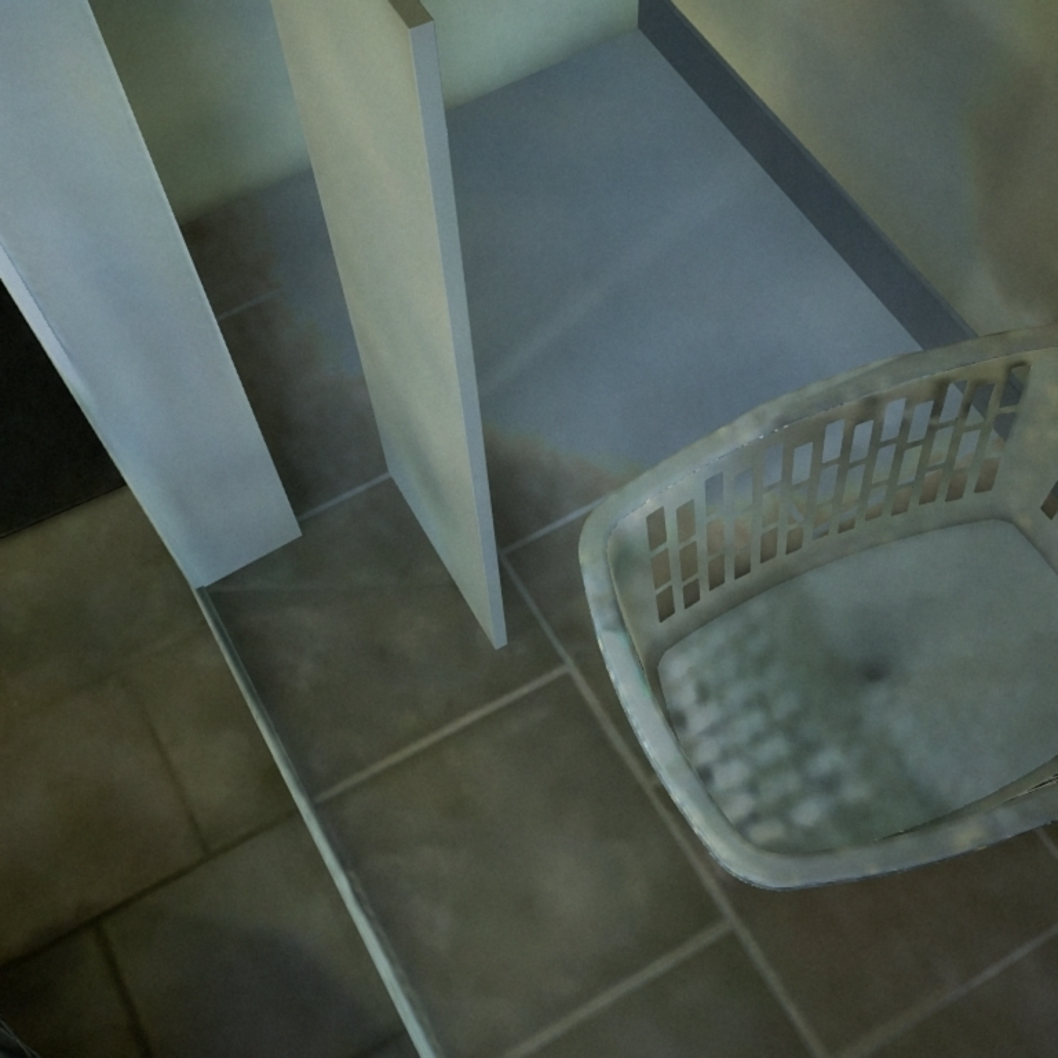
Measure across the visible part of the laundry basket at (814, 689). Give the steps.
Actual size ~ 44.2 cm
Edges: (805, 385), (912, 869)
Size in the image = sqrt((912 - 805)**2 + (869 - 385)**2) = 496 px
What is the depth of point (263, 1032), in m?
1.536
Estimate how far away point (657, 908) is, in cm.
123.0
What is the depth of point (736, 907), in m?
1.228
